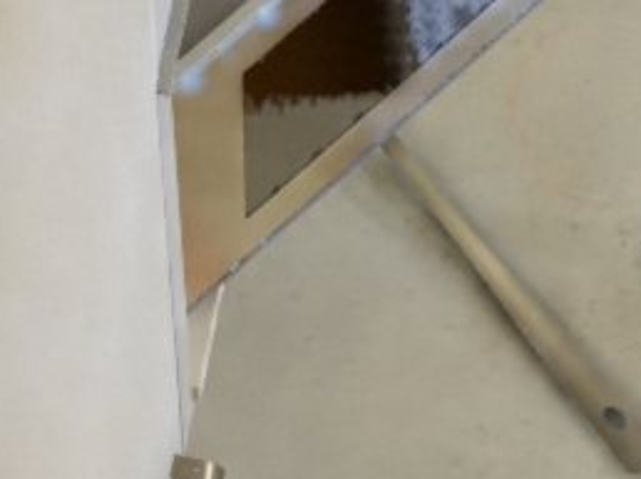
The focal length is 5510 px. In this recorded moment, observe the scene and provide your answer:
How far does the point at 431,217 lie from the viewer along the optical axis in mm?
2845

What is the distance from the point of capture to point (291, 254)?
9.312 feet

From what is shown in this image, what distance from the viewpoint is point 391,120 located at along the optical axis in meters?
2.281

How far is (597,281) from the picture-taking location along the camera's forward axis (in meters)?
2.834

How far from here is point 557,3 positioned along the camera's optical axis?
2884 mm

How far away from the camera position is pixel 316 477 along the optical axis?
279.9cm

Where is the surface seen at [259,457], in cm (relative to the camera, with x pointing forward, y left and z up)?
(280.2, 3.1, -11.1)

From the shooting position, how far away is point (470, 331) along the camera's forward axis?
2.825 meters

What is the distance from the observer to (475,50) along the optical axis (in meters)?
2.298

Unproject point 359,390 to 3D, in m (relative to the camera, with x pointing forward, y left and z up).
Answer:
(2.814, -0.020, -0.077)

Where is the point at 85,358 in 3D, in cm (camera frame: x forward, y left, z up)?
(179.8, 7.7, -3.9)

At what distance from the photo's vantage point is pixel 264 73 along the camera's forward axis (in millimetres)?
2098
